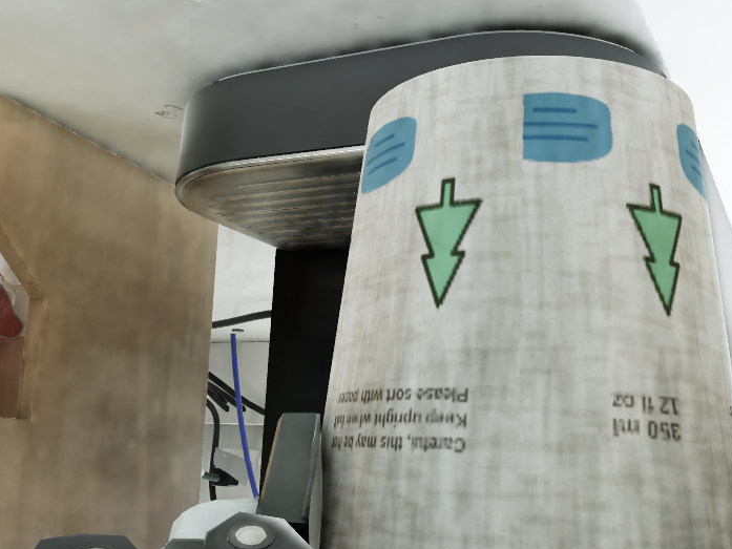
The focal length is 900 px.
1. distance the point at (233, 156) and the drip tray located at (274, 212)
roughly 2.2 in
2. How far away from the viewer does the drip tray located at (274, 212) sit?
roughly 14.8 in
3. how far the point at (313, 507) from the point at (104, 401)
roughly 12.3 in
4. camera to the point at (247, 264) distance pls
roughly 26.7 in
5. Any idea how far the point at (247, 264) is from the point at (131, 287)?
roughly 9.2 in
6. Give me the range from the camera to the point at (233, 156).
roughly 12.7 in
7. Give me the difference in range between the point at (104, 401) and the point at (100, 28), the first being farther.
roughly 4.4 in
